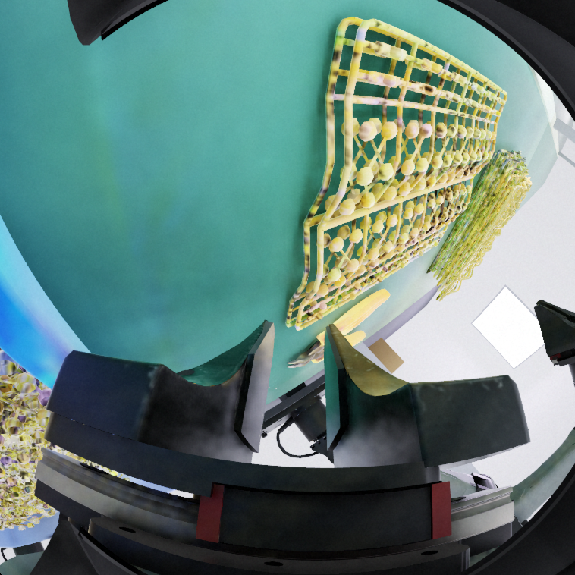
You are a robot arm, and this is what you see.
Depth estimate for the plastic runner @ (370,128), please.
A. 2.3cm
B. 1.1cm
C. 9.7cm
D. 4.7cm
C
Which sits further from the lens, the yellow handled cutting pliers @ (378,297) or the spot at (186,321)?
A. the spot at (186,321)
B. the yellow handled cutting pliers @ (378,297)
B
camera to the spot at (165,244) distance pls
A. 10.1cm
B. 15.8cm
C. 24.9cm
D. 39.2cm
A
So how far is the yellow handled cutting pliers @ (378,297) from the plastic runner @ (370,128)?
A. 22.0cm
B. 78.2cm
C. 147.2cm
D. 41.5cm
A
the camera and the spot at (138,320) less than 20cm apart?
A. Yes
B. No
A
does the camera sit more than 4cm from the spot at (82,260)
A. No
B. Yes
B
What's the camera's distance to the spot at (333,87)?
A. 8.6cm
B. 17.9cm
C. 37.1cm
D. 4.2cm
A
